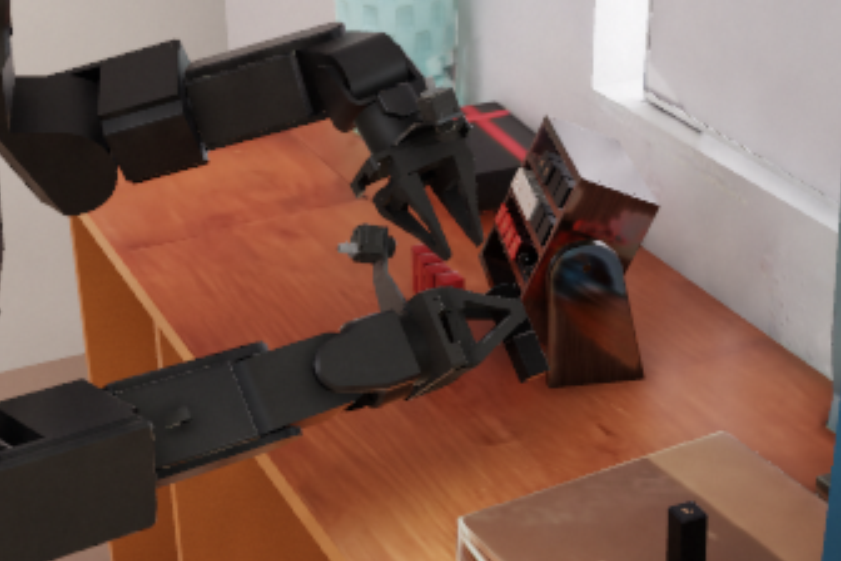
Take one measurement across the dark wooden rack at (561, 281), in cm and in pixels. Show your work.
Actual size ≈ 25.1 cm
Edges: (555, 388), (578, 125)
Size in pixels = sqrt((578 - 555)^2 + (388 - 125)^2) = 264 px
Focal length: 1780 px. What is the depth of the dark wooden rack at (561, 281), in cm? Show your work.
Depth = focal length * actual size / size in pixels = 1780 * 25.1 / 264 = 169.2 cm
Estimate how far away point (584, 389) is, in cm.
161.2
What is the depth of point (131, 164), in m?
1.617
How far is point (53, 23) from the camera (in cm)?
308.8
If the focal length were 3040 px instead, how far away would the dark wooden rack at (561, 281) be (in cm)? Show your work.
Depth = focal length * actual size / size in pixels = 3040 * 25.1 / 264 = 289.0 cm
